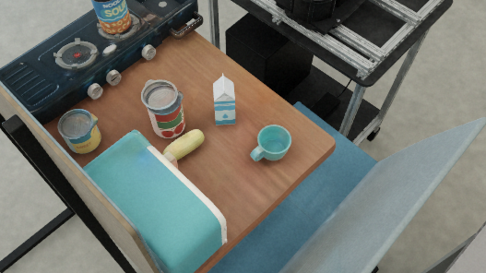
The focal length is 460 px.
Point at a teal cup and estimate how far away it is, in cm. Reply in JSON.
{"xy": [278, 146], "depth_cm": 84.0}
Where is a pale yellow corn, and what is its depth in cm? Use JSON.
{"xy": [191, 143], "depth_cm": 81.8}
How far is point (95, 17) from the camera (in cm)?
95.9
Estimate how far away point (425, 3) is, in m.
1.049
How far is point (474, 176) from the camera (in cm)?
153.6
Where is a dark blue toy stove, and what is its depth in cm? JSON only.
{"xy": [43, 73], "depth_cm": 88.8}
